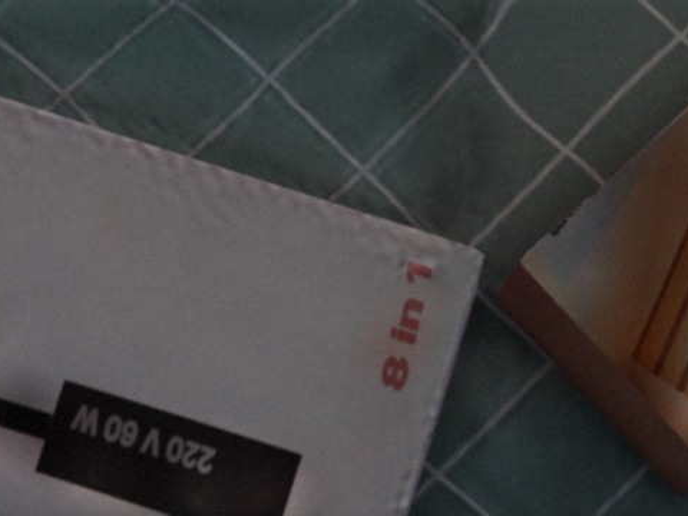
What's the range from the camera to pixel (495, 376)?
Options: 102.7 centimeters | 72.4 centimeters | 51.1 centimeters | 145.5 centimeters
72.4 centimeters
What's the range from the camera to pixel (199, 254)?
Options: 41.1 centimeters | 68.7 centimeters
68.7 centimeters
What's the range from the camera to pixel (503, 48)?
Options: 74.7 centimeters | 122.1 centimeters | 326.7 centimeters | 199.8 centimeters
74.7 centimeters
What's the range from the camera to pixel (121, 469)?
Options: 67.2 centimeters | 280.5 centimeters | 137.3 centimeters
67.2 centimeters
